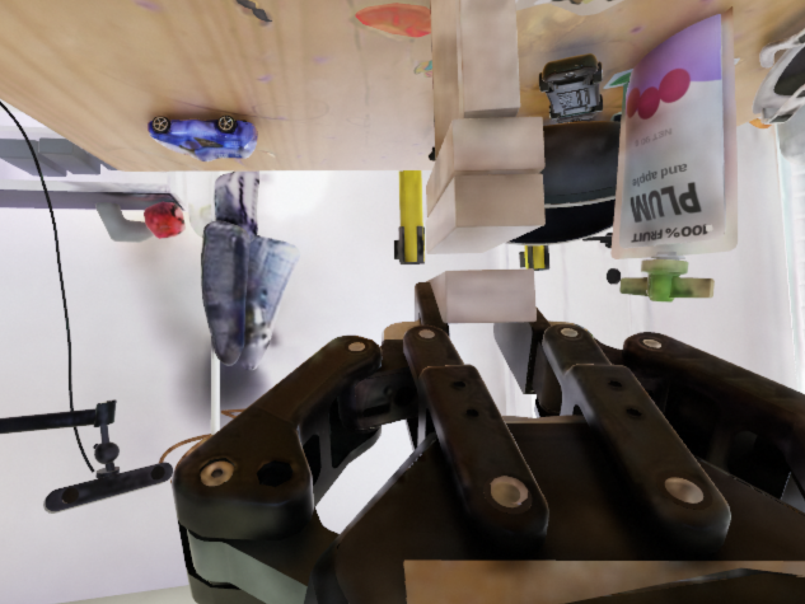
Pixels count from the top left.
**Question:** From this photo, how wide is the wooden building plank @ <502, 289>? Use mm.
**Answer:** Around 14 mm across.

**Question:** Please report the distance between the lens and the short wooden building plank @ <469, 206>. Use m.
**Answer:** Looks like 0.133 m.

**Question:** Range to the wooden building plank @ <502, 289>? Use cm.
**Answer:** Around 13.1 cm.

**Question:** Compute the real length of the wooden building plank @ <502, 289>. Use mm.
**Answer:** Maybe 30 mm.

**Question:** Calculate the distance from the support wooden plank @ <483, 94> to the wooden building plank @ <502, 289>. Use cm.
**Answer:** Close to 5.2 cm.

